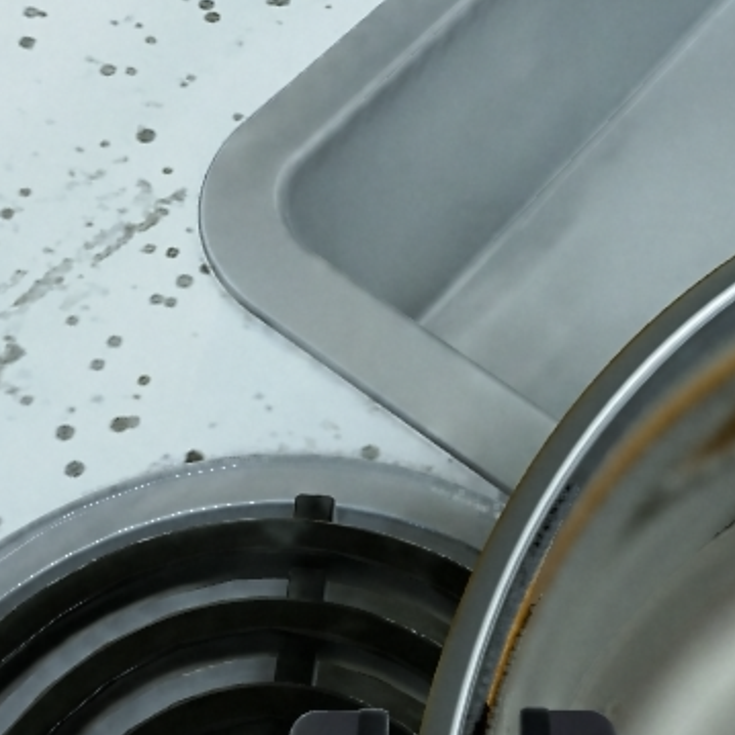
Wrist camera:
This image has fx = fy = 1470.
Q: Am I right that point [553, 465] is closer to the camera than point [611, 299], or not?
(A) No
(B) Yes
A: B
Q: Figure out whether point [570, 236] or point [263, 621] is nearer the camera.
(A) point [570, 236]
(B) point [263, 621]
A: B
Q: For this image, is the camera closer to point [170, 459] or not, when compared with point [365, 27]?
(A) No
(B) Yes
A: B
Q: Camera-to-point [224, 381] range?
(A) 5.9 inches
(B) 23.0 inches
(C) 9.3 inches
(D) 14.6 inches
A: C
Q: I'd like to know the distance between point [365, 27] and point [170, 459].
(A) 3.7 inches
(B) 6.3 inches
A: A
